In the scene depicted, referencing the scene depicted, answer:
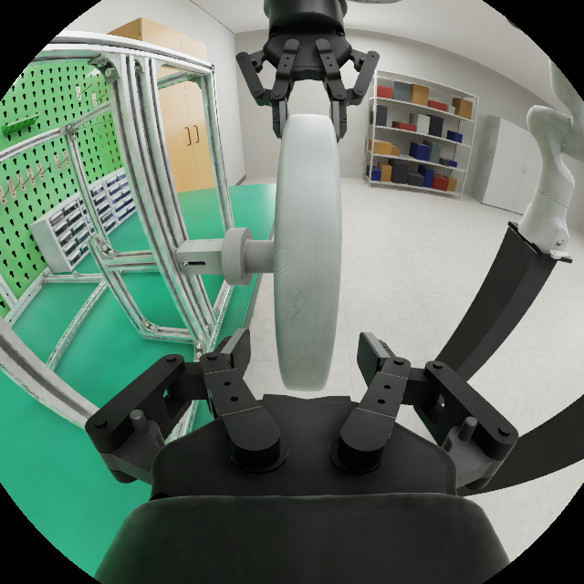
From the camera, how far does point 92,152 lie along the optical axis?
2.336 feet

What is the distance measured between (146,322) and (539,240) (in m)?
0.94

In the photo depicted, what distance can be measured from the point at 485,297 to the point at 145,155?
0.92m

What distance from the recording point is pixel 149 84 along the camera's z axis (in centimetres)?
14.4

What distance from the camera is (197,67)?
8.56 inches

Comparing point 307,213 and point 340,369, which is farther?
point 340,369

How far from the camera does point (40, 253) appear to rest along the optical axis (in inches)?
21.40

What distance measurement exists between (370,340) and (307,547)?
12.0cm

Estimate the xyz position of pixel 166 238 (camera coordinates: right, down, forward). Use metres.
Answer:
(-0.142, -0.060, 0.242)

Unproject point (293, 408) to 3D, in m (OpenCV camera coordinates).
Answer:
(0.000, 0.038, 0.071)

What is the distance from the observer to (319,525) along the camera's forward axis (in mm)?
15

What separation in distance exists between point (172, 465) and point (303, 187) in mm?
128

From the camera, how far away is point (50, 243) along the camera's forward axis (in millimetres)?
517

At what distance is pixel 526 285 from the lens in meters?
0.46

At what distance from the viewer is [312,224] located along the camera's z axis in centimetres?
11.8

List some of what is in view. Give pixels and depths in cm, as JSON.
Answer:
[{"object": "gray wheel", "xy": [302, 240], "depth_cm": 11.9}]

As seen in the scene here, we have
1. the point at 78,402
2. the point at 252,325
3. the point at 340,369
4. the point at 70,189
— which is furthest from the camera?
the point at 252,325

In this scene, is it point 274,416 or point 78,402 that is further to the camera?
point 78,402
